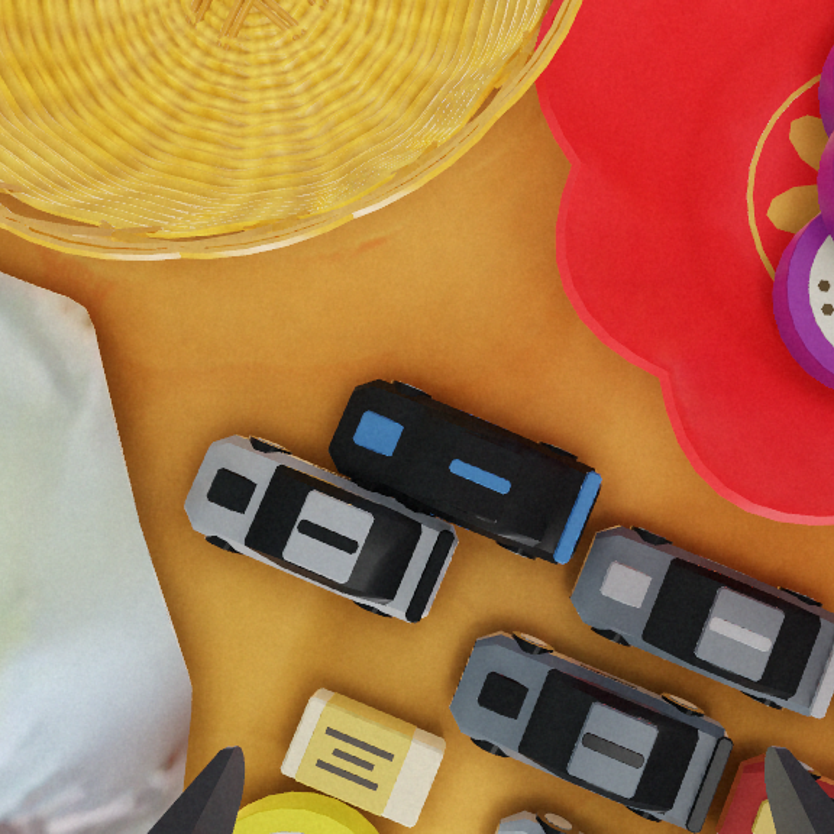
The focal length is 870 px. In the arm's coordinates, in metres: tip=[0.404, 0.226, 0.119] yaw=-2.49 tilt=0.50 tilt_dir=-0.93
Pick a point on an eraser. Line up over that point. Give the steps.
Eraser: pixel (354, 766)
Where the gripper would land: (505, 609)
Error right in the picture ≈ -0.036 m
Error up in the picture ≈ -0.036 m
Picture right, in the arm's axes = (cos(yaw), sin(yaw)) = (cos(-2.49), sin(-2.49)) = (-0.795, -0.606)
Picture up, in the arm's axes = (-sin(yaw), cos(yaw)) = (0.606, -0.795)
Move = error right * picture right + error up * picture up = -0.036 * (-0.795, -0.606) + (-0.036) * (0.606, -0.795) = (0.007, 0.050) m
Goal = tip + move = (0.404, 0.226) + (0.007, 0.050) = (0.411, 0.276) m
Distance to move = sqrt(0.007^2 + 0.050^2) = 0.050 m
Lined up before moving (within 0.02 m)? 0.050 >= 0.02, so no
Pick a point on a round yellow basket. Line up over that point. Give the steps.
Round yellow basket: pixel (122, 142)
Where the gripper would land: (505, 609)
Error right in the picture ≈ -0.101 m
Error up in the picture ≈ 0.123 m
Picture right, in the arm's axes = (cos(yaw), sin(yaw)) = (cos(-2.49), sin(-2.49)) = (-0.795, -0.606)
Picture up, in the arm's axes = (-sin(yaw), cos(yaw)) = (0.606, -0.795)
Move = error right * picture right + error up * picture up = -0.101 * (-0.795, -0.606) + 0.123 * (0.606, -0.795) = (0.155, -0.037) m
Goal = tip + move = (0.404, 0.226) + (0.155, -0.037) = (0.559, 0.189) m
Distance to move = sqrt(0.155^2 + (-0.037)^2) = 0.159 m
Lined up before moving (within 0.02 m)? 0.159 >= 0.02, so no
